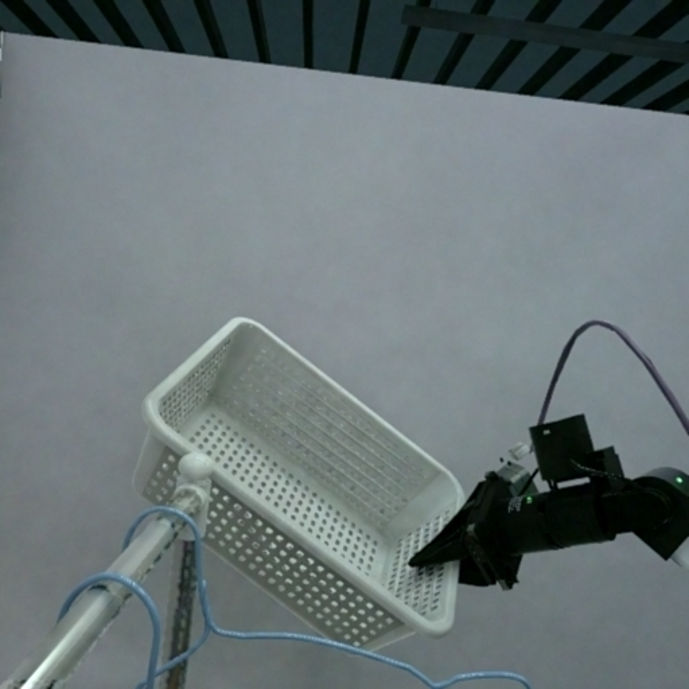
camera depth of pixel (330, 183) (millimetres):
912
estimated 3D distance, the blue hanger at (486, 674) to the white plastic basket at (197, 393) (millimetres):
418
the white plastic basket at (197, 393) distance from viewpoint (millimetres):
749
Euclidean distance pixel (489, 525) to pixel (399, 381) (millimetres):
287
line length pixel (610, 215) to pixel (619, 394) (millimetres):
244
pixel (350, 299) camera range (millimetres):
921
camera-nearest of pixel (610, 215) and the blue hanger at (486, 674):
blue hanger at (486, 674)
